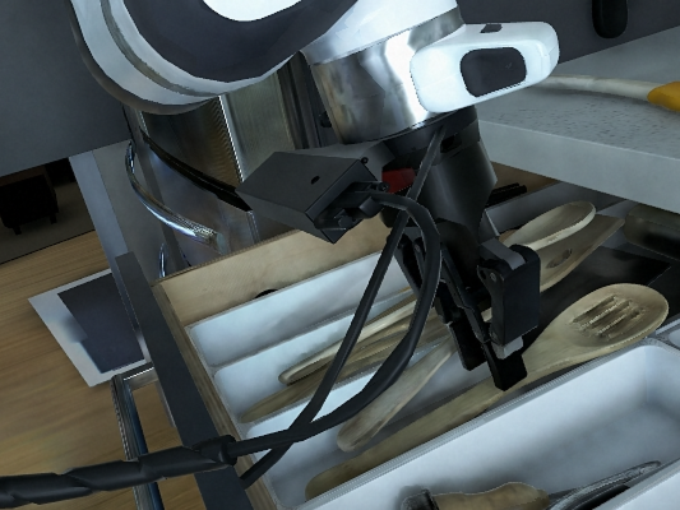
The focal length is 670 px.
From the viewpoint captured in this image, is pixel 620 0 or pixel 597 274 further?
pixel 620 0

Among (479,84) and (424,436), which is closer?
(479,84)

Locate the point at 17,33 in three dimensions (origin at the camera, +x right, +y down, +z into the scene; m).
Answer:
(-0.680, -0.466, 1.395)

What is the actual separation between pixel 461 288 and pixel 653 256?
1.115ft

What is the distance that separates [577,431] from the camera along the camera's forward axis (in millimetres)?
445

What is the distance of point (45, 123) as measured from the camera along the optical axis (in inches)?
57.75

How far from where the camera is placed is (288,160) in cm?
38.1

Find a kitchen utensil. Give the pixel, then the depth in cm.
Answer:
(656, 94), 54.6 cm

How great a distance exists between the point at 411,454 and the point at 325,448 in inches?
4.02

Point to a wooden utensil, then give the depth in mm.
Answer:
(398, 324), 543 mm

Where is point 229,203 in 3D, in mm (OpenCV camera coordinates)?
(-126, -59, 755)

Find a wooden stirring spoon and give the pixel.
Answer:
(540,237)

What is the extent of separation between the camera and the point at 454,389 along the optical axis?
0.520m

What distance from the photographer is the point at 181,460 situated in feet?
0.726

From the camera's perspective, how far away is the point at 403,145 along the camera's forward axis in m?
0.360

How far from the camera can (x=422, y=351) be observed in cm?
50.2

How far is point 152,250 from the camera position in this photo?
5.576 ft

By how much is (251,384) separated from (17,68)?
117.4 cm

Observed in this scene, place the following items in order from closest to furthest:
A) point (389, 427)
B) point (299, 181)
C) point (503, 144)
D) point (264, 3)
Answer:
1. point (264, 3)
2. point (299, 181)
3. point (389, 427)
4. point (503, 144)

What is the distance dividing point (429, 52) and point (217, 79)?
108 millimetres
